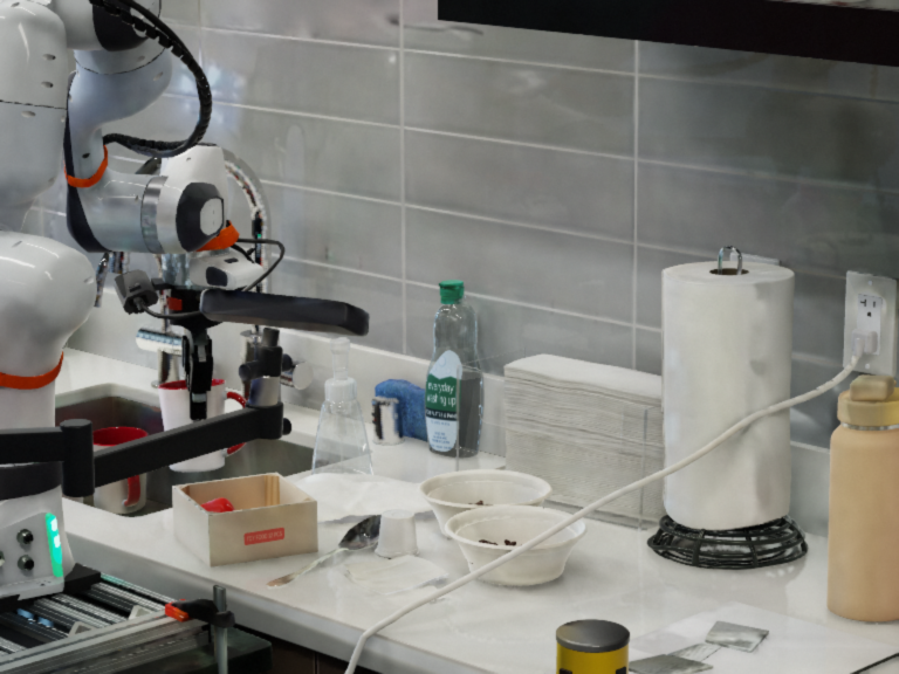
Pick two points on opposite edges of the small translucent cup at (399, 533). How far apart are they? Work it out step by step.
Physical size ≈ 4.2 cm
Edges: (379, 533), (416, 533)
Size in the image = 416 - 379 = 37 px
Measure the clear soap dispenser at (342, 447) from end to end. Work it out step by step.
Physical size ≈ 9.1 cm
Edges: (342, 402), (342, 474)
Size in the image = 474 - 402 = 72 px
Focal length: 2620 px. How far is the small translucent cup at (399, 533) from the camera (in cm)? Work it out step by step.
Depth = focal length · physical size / size in the image = 2620 · 4.2 / 37 = 297.4 cm
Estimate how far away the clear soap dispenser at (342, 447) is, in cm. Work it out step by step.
Depth = focal length · physical size / size in the image = 2620 · 9.1 / 72 = 331.1 cm
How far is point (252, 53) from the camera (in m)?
3.613
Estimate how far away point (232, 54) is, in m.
3.643
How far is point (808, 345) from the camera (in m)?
3.015
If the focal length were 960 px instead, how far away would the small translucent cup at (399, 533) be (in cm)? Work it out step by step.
Depth = focal length · physical size / size in the image = 960 · 4.2 / 37 = 109.0 cm
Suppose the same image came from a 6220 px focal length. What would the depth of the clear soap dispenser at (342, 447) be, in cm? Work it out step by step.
Depth = focal length · physical size / size in the image = 6220 · 9.1 / 72 = 786.1 cm
